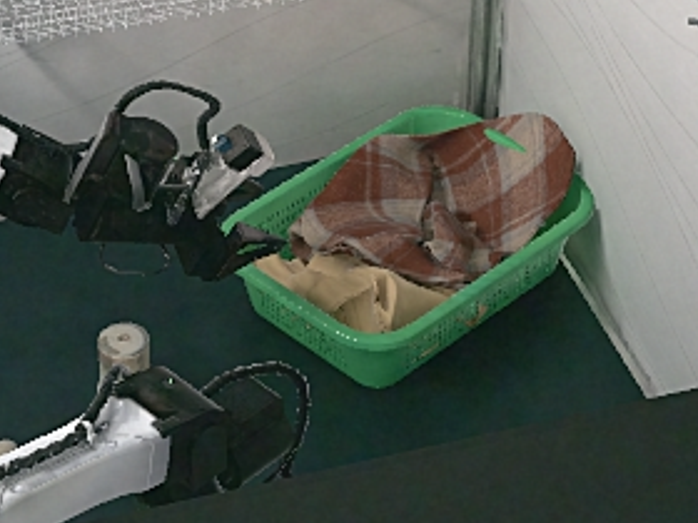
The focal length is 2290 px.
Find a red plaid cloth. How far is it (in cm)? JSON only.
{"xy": [435, 205], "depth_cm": 249.3}
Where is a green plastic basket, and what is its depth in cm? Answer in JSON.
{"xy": [537, 265], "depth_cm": 246.1}
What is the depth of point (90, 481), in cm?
165.9
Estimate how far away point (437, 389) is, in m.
2.36
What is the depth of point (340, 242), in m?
2.41
